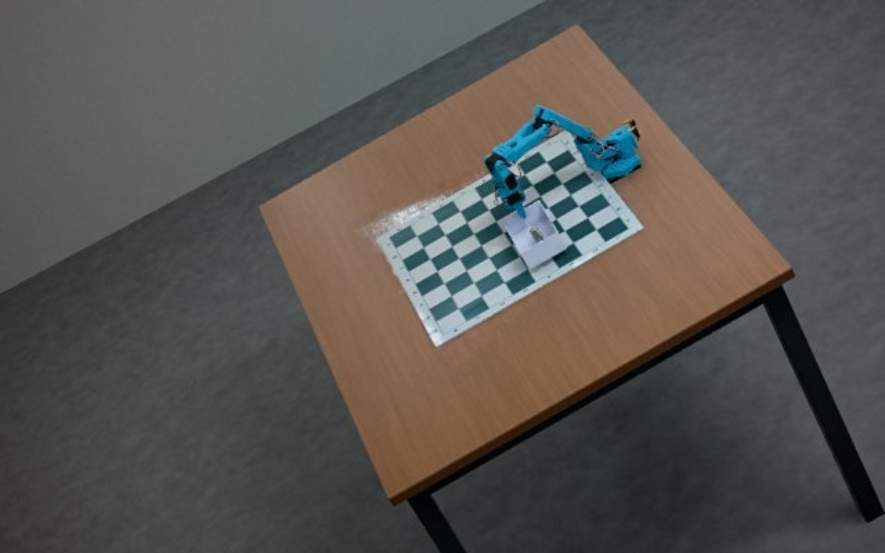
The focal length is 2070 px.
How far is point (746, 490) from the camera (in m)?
4.745
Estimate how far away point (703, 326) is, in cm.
408.9
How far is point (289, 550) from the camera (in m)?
5.293
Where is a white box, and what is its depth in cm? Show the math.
Pixel: (541, 249)
Opposite edges: (515, 245), (553, 224)
Span in pixels = √((553 - 515)² + (245 - 224)²) = 43 px
True span ≈ 9.4 cm
Depth = focal length · true span / span in pixels = 2070 · 9.4 / 43 = 452.5 cm
